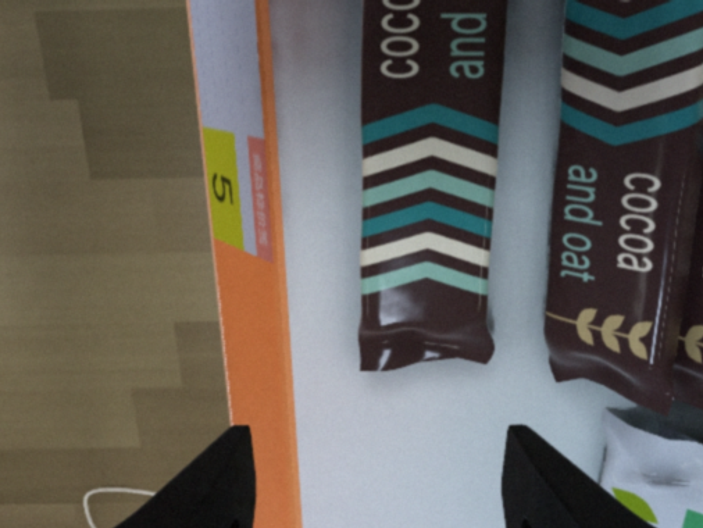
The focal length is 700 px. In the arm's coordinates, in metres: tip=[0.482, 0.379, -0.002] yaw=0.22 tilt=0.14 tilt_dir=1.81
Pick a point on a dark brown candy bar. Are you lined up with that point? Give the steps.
Dark brown candy bar: at (411, 131)
Going straight down, the gripper lands at: (375, 293)
Error right in the picture ~ 0.009 m
Error up in the picture ~ 0.042 m
Picture right, in the arm's axes = (cos(yaw), sin(yaw)) = (cos(0.22), sin(0.22)) = (0.976, 0.218)
Picture up, in the arm's axes = (-sin(yaw), cos(yaw)) = (-0.218, 0.976)
Move = error right * picture right + error up * picture up = 0.009 * (0.976, 0.218) + 0.042 * (-0.218, 0.976) = (0.000, 0.043) m
Target = tip + move = (0.482, 0.379) + (0.000, 0.043) = (0.482, 0.422) m
Length of the move = sqrt(0.000**2 + 0.043**2) = 0.043 m
Lined up (within 0.02 m)? 0.043 >= 0.02, so no
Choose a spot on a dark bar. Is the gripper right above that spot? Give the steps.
Dark bar: at (648, 163)
Going straight down, the gripper lands at: (375, 293)
Error right in the picture ~ 0.063 m
Error up in the picture ~ 0.035 m
Picture right, in the arm's axes = (cos(yaw), sin(yaw)) = (cos(0.22), sin(0.22)) = (0.976, 0.218)
Picture up, in the arm's axes = (-sin(yaw), cos(yaw)) = (-0.218, 0.976)
Move = error right * picture right + error up * picture up = 0.063 * (0.976, 0.218) + 0.035 * (-0.218, 0.976) = (0.054, 0.048) m
Target = tip + move = (0.482, 0.379) + (0.054, 0.048) = (0.536, 0.427) m
Length of the move = sqrt(0.054**2 + 0.048**2) = 0.072 m
Lined up (within 0.02 m)? 0.072 >= 0.02, so no
